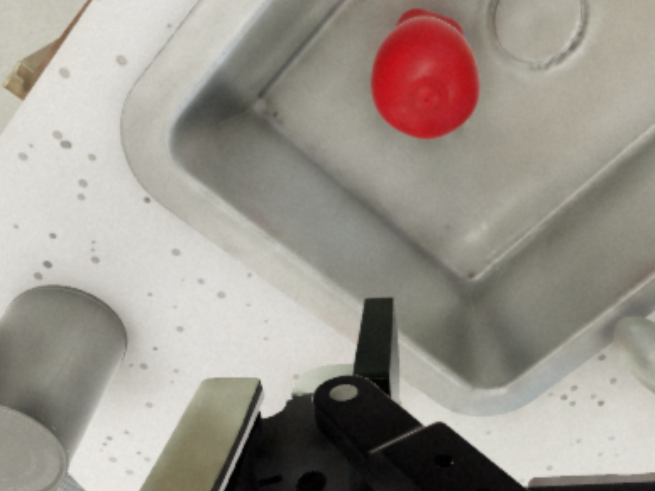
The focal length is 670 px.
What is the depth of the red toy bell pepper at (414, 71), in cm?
23.3
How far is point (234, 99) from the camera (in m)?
0.246
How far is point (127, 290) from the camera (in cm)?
24.4
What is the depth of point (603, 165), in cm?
29.9
